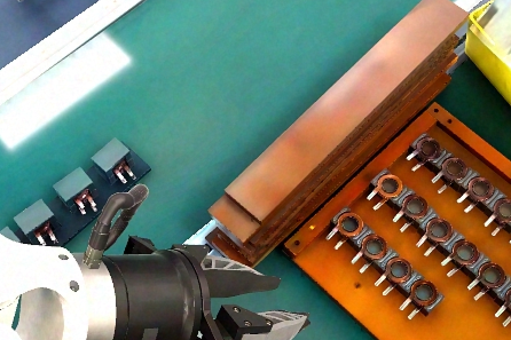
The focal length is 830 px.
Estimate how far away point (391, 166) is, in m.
0.838
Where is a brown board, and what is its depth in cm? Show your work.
Position in the image: (272, 168)
Opposite edges: (330, 87), (365, 122)
Size in pixels = √((365 − 330)² + (122 − 87)²) = 49 px
Actual size ≈ 4.9 cm
Depth = focal length × actual size ÷ size in pixels = 830 × 4.9 ÷ 49 = 83.0 cm
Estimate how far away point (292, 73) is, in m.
0.902
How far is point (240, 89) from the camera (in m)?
0.896
